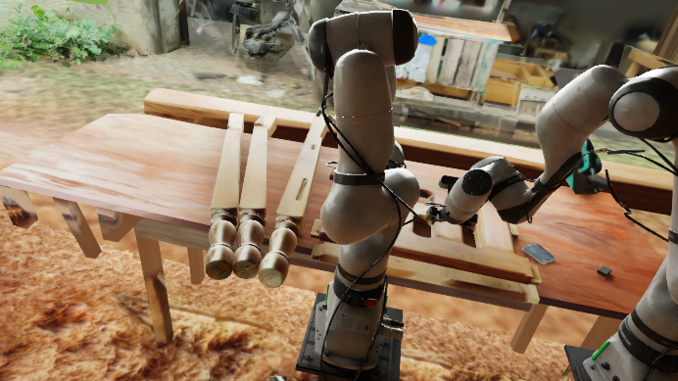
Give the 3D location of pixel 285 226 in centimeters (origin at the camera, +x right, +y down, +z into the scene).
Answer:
(-16.4, 11.1, 129.4)

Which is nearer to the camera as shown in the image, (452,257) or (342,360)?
(342,360)

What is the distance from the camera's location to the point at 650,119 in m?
0.73

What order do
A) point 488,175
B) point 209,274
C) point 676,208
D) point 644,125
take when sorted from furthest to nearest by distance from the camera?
1. point 209,274
2. point 488,175
3. point 676,208
4. point 644,125

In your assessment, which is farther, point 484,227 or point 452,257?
point 484,227

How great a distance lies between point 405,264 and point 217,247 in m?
0.55

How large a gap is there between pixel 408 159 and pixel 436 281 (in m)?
0.94

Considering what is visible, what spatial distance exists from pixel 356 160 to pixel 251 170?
0.84 metres

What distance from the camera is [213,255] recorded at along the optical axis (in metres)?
1.13

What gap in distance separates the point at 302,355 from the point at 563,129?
74.9cm

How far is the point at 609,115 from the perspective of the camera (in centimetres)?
78.3

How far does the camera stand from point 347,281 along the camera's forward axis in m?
0.94

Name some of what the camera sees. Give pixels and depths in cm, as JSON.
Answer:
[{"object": "blue-grey sandpaper sheet", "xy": [534, 249], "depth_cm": 144.2}, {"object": "turned wooden furniture leg", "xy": [251, 199], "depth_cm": 138.1}]

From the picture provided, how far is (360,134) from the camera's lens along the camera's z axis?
0.78m

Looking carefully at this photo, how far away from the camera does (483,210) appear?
141.7 cm

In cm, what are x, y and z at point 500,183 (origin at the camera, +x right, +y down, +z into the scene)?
(40.4, -1.7, 107.9)

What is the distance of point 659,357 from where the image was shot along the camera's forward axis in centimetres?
86.8

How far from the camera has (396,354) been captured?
998 millimetres
